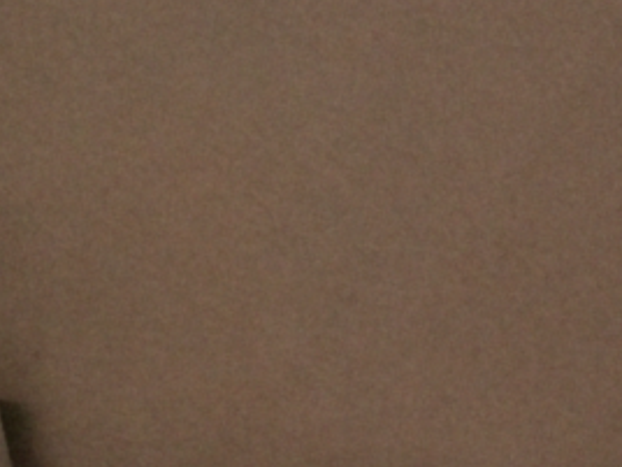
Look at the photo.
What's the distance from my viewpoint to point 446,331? 34.3 cm
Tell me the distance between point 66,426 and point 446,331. 6.6 cm
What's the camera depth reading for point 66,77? 34.2 cm
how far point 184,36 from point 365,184 3.7 cm
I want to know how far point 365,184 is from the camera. 34.0 cm
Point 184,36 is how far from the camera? 33.9 cm
